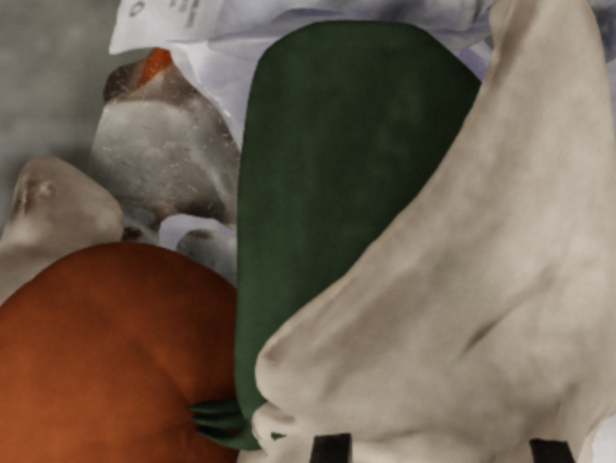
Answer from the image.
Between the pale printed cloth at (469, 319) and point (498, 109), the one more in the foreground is point (498, 109).
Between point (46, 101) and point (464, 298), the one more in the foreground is point (464, 298).
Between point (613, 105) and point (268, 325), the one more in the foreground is point (268, 325).
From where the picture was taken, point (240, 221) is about 14 centimeters away.
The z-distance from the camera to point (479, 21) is 15 centimeters.
